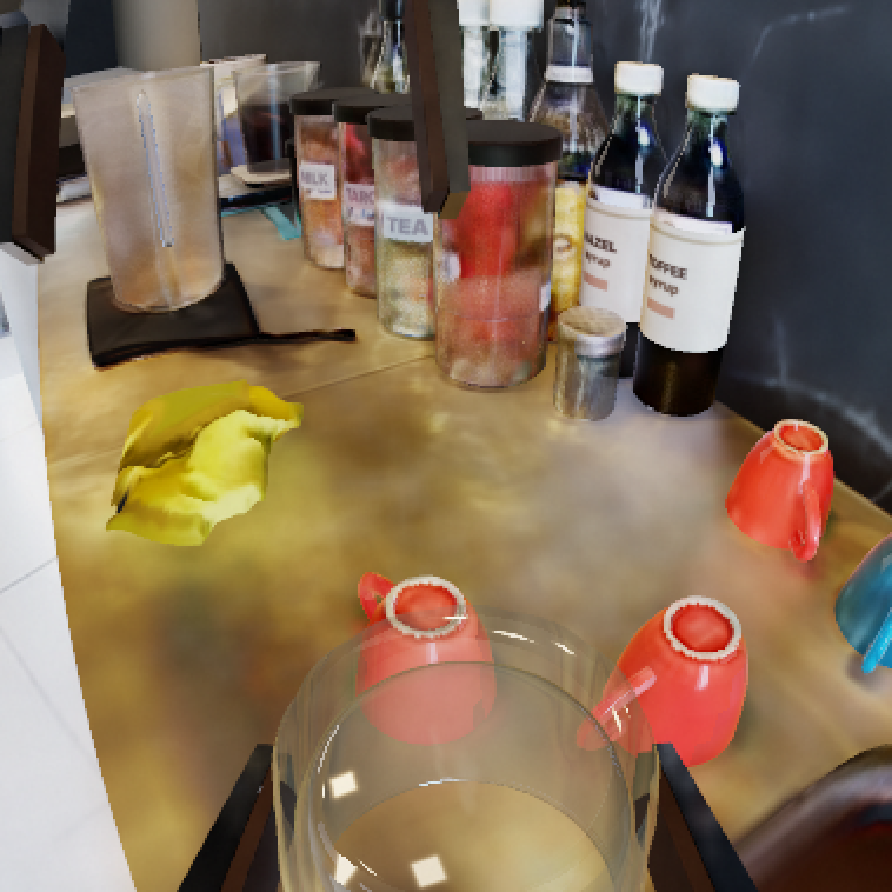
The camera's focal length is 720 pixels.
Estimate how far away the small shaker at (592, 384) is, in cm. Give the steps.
Actual span ≈ 4.2 cm
Opposite edges: (555, 380), (616, 387)
Apparent span = √((616 − 555)² + (387 − 380)²) = 61 px
Depth = focal length × actual span / apparent span = 720 × 4.2 / 61 = 49.6 cm
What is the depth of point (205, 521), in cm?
37.3
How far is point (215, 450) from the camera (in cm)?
40.2
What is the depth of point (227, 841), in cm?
9.0
